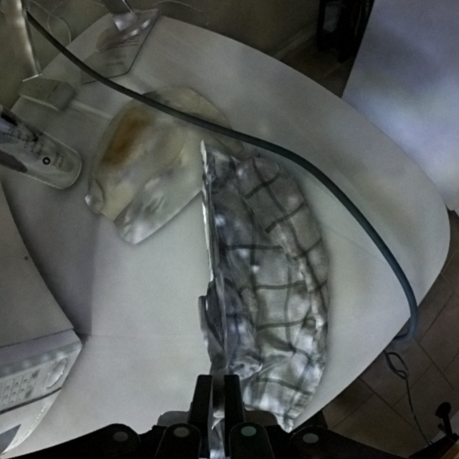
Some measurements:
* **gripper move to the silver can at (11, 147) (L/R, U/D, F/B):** Left: 21 cm, then up: 16 cm, then forward: 6 cm.
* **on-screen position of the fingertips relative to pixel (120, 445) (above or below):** Above.
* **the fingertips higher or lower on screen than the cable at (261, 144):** Lower.
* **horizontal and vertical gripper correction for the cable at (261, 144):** Right: 4 cm, then up: 17 cm.
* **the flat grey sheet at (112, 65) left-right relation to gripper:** Left.
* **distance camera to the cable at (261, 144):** 23 cm.
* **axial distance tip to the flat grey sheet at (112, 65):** 19 cm.
